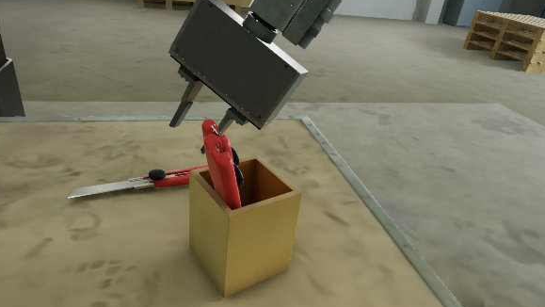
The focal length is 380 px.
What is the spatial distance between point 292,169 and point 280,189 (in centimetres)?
21.2

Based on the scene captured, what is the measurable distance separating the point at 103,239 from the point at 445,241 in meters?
1.559

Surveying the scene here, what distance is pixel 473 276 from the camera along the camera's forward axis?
4.784 ft

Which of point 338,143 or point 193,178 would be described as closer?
point 193,178

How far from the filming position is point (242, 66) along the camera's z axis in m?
0.446

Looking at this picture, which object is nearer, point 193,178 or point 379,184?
point 193,178

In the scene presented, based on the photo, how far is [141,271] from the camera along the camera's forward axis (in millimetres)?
380

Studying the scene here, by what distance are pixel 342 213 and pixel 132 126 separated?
15.34 inches

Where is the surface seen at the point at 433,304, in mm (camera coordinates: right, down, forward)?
(165, 155, 383)

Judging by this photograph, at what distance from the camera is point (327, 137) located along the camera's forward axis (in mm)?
2420

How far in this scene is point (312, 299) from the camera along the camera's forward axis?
1.220 feet

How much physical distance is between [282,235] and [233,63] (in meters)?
0.210

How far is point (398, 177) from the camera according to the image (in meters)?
2.067

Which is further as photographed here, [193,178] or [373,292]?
[373,292]

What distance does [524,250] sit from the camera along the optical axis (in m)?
1.628

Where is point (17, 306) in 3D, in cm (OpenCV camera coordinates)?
(-22.4, 13.4, 33.2)

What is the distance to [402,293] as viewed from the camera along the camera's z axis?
0.392m
